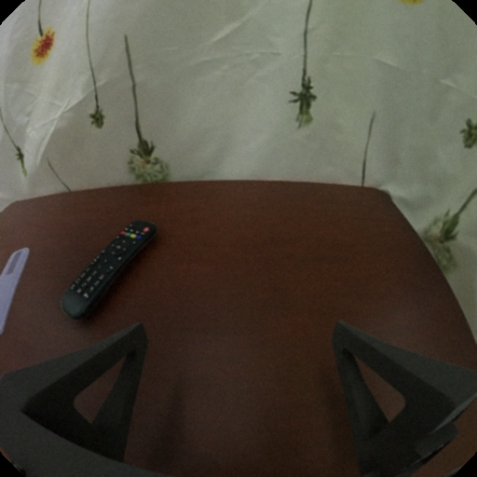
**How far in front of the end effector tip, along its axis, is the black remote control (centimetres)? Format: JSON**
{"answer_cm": 7}

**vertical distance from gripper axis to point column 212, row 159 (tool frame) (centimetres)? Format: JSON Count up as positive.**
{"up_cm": 9}

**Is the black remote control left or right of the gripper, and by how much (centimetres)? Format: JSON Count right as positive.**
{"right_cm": -14}

